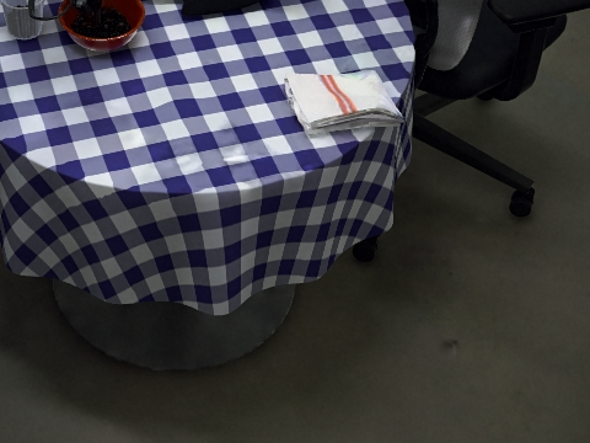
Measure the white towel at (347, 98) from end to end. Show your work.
Actual size ≈ 18.4 cm
Endpoints: (290, 104), (389, 94)
Size in the image = sqrt((389 - 290)^2 + (104 - 94)^2) = 100 px
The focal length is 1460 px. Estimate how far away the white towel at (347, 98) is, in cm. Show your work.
Distance from the camera = focal length * actual size / size in the image = 1460 * 18.4 / 100 = 268.6 cm
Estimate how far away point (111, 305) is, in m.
3.287
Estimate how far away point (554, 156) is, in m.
3.683
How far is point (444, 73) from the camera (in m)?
3.134
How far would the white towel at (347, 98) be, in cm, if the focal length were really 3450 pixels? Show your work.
Distance from the camera = focal length * actual size / size in the image = 3450 * 18.4 / 100 = 634.8 cm
